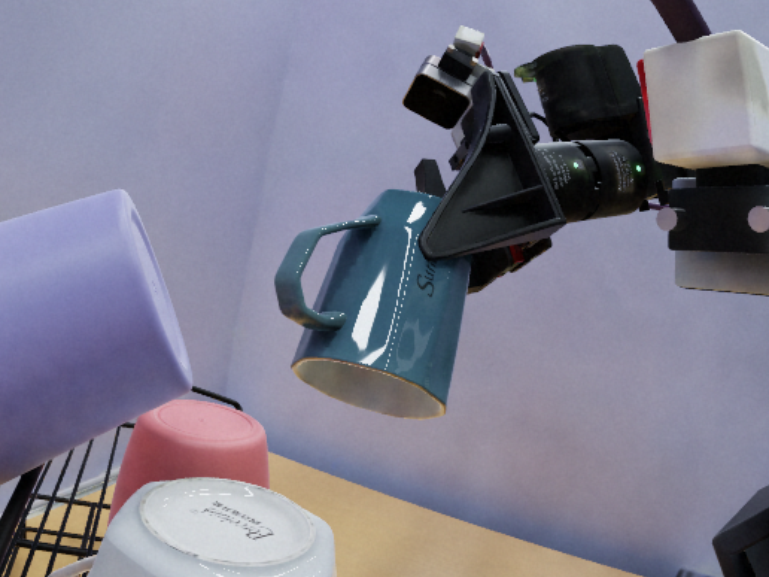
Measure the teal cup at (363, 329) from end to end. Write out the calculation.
Physical size ≈ 12.5 cm
Endpoints: (351, 405), (386, 189)
Size in the image = sqrt((386 - 351)^2 + (405 - 189)^2) = 219 px
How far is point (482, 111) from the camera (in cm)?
30.6
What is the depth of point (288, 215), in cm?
86.4
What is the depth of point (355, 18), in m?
0.78
